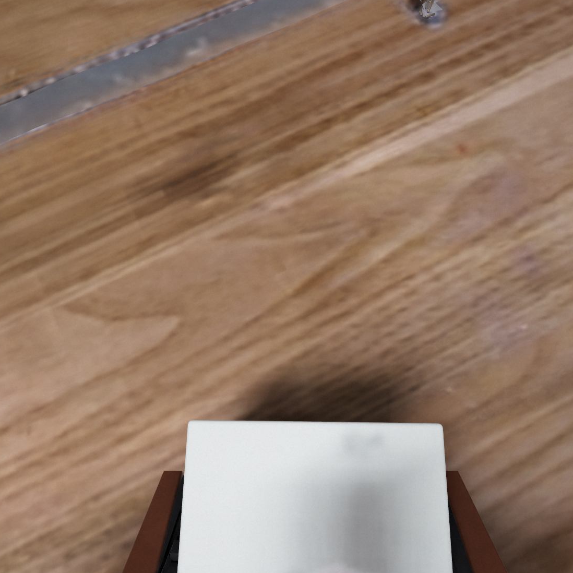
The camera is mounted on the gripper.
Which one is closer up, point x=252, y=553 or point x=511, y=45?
Point x=252, y=553

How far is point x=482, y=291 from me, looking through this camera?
19.5 cm

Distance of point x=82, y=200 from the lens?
20.7 cm

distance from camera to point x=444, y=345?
19.0 cm

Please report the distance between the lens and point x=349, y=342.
19.0 cm

